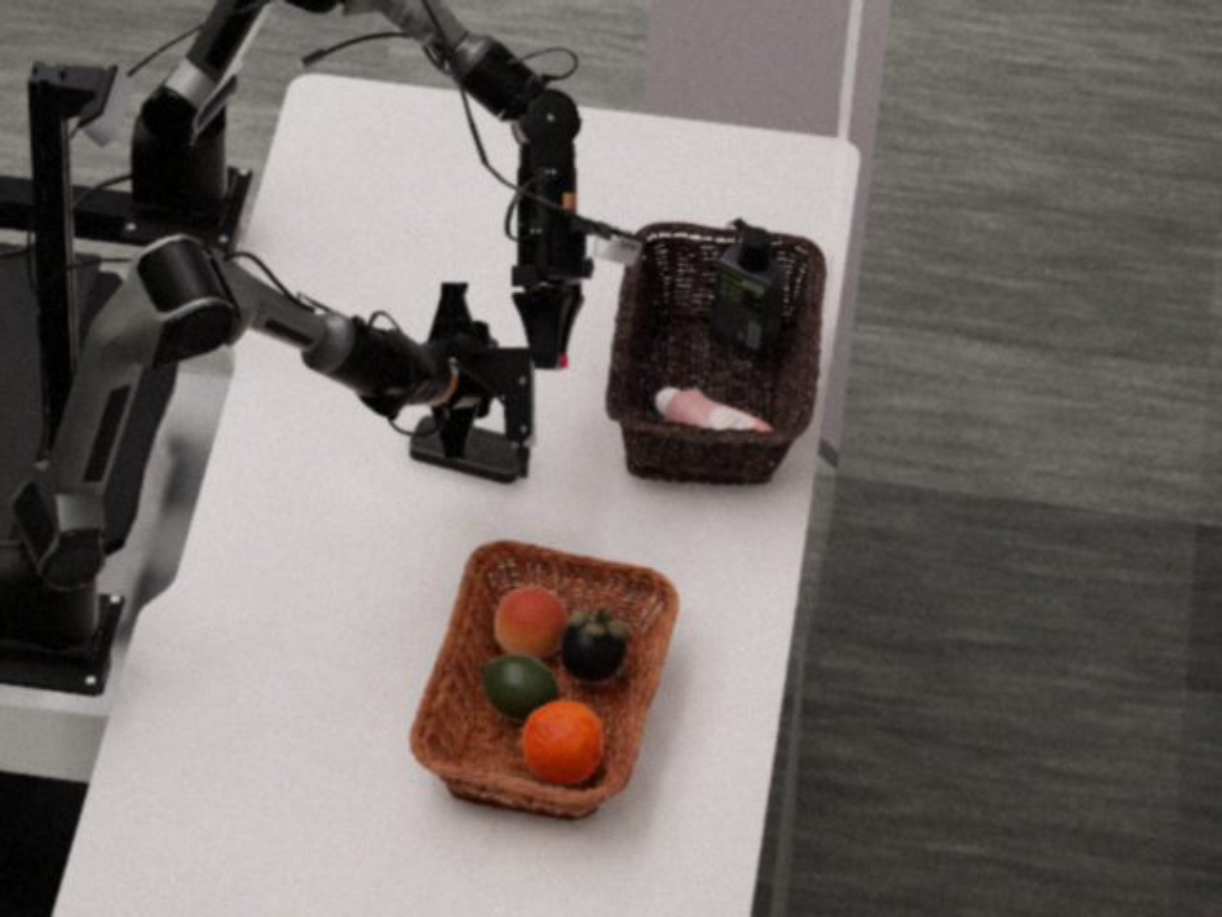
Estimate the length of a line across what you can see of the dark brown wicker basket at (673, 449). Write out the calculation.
True size: about 20.2 cm
Opposite edges: (611, 341), (818, 366)
Size in the image = sqrt((818 - 611)^2 + (366 - 341)^2) = 209 px
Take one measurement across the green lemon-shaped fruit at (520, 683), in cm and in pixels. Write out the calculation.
True size: about 6.3 cm
Opposite edges: (488, 700), (549, 670)
Size in the image = sqrt((549 - 488)^2 + (700 - 670)^2) = 68 px
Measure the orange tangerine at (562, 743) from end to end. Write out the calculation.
True size: about 7.3 cm
Opposite edges: (562, 701), (562, 782)
Size in the image = 782 - 701 = 81 px
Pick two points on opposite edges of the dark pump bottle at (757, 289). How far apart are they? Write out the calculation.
True size: about 6.8 cm
Opposite edges: (716, 283), (784, 293)
Size in the image = sqrt((784 - 716)^2 + (293 - 283)^2) = 69 px
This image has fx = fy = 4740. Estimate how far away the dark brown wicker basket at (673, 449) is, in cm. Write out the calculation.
Distance = focal length * true size / size in the image = 4740 * 20.2 / 209 = 458.1 cm
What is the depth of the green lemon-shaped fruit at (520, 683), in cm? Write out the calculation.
Distance = focal length * true size / size in the image = 4740 * 6.3 / 68 = 439.1 cm
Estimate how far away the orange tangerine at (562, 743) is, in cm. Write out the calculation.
Distance = focal length * true size / size in the image = 4740 * 7.3 / 81 = 427.2 cm
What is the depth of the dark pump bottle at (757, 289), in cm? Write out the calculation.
Distance = focal length * true size / size in the image = 4740 * 6.8 / 69 = 467.1 cm
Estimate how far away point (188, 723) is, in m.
4.353
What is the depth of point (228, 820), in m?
4.271
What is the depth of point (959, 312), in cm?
592.7
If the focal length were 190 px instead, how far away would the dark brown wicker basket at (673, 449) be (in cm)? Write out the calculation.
Distance = focal length * true size / size in the image = 190 * 20.2 / 209 = 18.4 cm
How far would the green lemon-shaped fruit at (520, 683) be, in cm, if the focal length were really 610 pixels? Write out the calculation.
Distance = focal length * true size / size in the image = 610 * 6.3 / 68 = 56.5 cm
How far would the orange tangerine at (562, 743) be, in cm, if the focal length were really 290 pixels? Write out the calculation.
Distance = focal length * true size / size in the image = 290 * 7.3 / 81 = 26.1 cm
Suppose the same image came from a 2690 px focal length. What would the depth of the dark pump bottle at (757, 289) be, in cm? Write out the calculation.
Distance = focal length * true size / size in the image = 2690 * 6.8 / 69 = 265.1 cm
